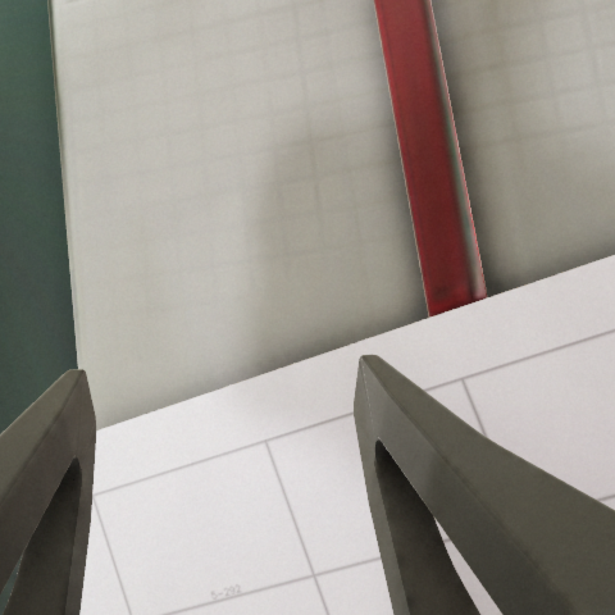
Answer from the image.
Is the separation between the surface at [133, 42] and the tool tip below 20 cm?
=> Yes.
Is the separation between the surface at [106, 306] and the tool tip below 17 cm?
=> Yes.
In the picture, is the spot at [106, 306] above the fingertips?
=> Yes.
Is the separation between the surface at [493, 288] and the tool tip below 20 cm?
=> Yes.
